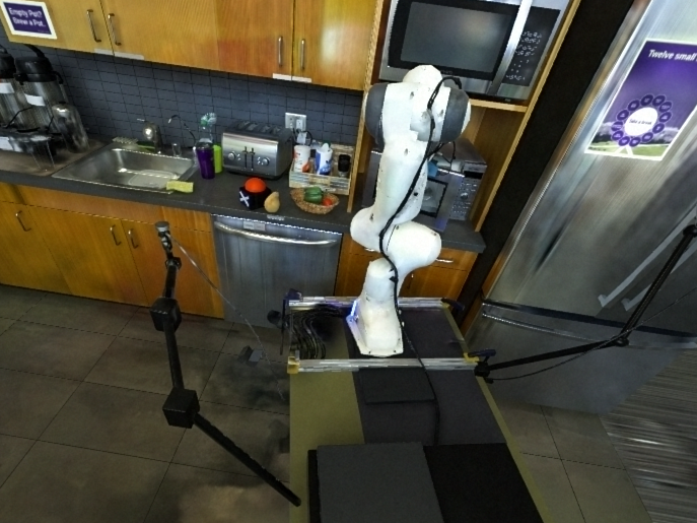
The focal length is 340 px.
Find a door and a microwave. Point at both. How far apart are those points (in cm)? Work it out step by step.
Door: pixel (78, 241), depth ≈ 175.1 cm
Microwave: pixel (481, 44), depth ≈ 112.8 cm
Offset in the image plane ≈ 186.9 cm
Depth offset = 175.1 - 112.8 = 62.3 cm
Distance = sqrt(offset in the image plane^2 + depth offset^2) = sqrt(186.9^2 + 62.3^2) = 197.0 cm
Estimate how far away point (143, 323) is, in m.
2.049
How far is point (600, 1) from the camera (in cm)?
97.2
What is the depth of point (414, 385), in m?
0.976
